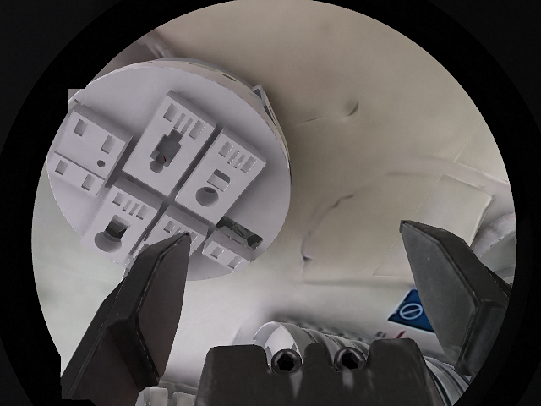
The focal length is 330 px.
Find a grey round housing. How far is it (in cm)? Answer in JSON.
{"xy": [112, 139], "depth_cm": 12.6}
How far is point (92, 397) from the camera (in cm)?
7.2
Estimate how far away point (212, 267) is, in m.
0.168
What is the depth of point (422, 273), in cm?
11.1
